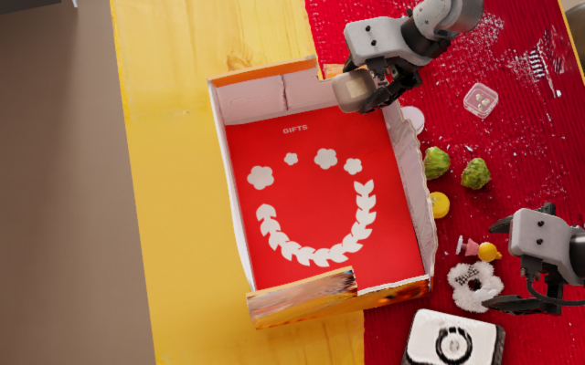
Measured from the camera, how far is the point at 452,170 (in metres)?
2.042

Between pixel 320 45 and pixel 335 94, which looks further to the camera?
pixel 320 45

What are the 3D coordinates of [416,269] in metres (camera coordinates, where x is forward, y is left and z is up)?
(1.976, -0.150, -0.106)

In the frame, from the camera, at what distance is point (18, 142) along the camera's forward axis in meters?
2.910

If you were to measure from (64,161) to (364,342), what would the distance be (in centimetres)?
108.8

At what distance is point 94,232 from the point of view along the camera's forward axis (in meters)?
2.830

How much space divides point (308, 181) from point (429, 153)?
15.4cm

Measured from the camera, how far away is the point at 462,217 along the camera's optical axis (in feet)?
6.605

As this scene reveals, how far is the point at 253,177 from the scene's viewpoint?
2.042 meters

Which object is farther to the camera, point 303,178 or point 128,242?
point 128,242

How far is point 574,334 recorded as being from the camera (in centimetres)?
194.4

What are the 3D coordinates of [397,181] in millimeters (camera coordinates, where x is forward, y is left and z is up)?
(2027, -130, 2)

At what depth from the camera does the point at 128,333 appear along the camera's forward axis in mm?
2748

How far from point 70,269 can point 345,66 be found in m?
0.962

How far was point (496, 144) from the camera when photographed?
2055 mm

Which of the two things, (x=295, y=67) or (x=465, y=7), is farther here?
(x=295, y=67)

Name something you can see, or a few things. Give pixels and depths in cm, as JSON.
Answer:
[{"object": "orange cardboard box", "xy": [356, 248], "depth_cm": 199.2}, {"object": "white fluffy scrunchie", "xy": [481, 274], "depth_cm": 196.4}]

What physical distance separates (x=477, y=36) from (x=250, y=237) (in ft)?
1.337
